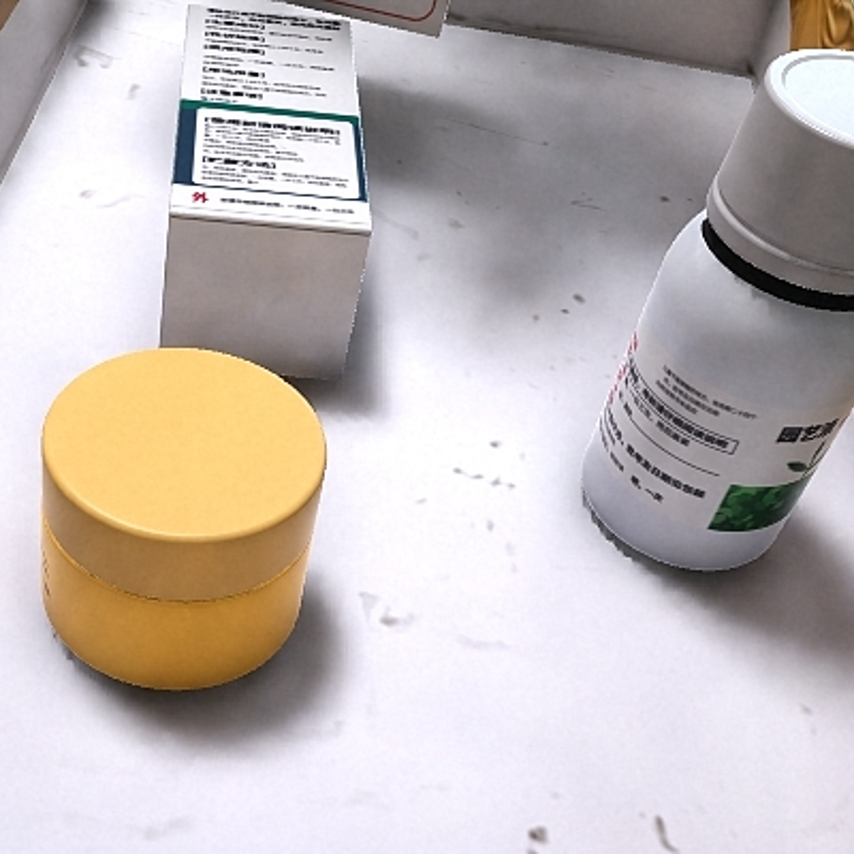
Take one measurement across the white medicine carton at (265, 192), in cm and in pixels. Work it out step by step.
Physical span ≈ 3.4 cm
Edge pixels: (171, 183), (369, 202)
Span in the image = √((369 − 171)² + (202 − 183)²) = 199 px
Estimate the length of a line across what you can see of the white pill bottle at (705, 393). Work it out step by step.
Physical span ≈ 3.3 cm
Edge pixels: (623, 360), (830, 444)
Span in the image = √((830 − 623)² + (444 − 360)²) = 223 px
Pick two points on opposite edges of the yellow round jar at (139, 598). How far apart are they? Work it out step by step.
Physical span ≈ 3.8 cm
Edge pixels: (40, 583), (294, 623)
Span in the image = √((294 − 40)² + (623 − 583)²) = 257 px
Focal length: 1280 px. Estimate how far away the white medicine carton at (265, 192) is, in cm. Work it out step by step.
Distance = focal length × physical span / span in the image = 1280 × 3.4 / 199 = 21.9 cm
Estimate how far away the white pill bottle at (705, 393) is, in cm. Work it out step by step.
Distance = focal length × physical span / span in the image = 1280 × 3.3 / 223 = 18.9 cm
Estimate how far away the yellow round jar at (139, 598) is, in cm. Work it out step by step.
Distance = focal length × physical span / span in the image = 1280 × 3.8 / 257 = 18.9 cm
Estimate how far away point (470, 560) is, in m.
0.21
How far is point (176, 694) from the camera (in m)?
0.19
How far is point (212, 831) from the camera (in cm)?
17.3
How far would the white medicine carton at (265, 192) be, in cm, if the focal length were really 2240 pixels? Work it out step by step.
Distance = focal length × physical span / span in the image = 2240 × 3.4 / 199 = 38.3 cm
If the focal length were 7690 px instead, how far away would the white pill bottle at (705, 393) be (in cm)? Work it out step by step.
Distance = focal length × physical span / span in the image = 7690 × 3.3 / 223 = 113.8 cm
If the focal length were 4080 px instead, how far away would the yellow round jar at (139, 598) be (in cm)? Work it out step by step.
Distance = focal length × physical span / span in the image = 4080 × 3.8 / 257 = 60.3 cm
